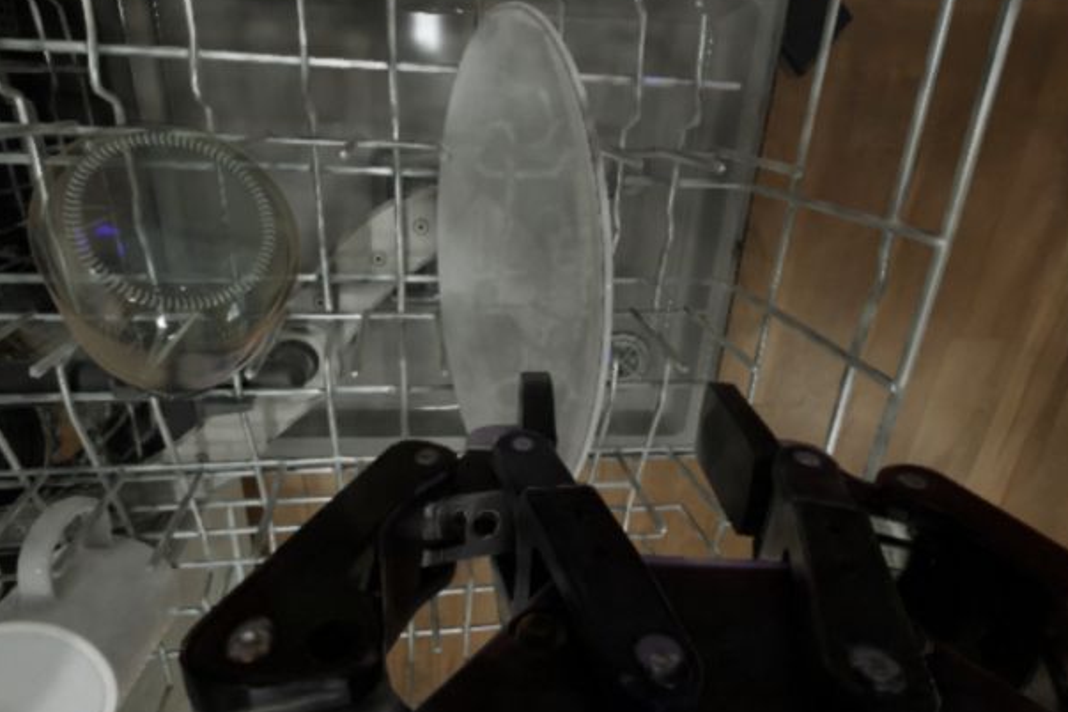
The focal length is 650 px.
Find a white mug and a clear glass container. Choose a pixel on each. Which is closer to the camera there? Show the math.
White mug: pixel (36, 638), depth ≈ 31.4 cm
Clear glass container: pixel (220, 236), depth ≈ 20.6 cm
Depths: 20.6 < 31.4
Closer: clear glass container
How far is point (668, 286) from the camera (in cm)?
81.1
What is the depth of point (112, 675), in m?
0.324
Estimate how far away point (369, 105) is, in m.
0.690
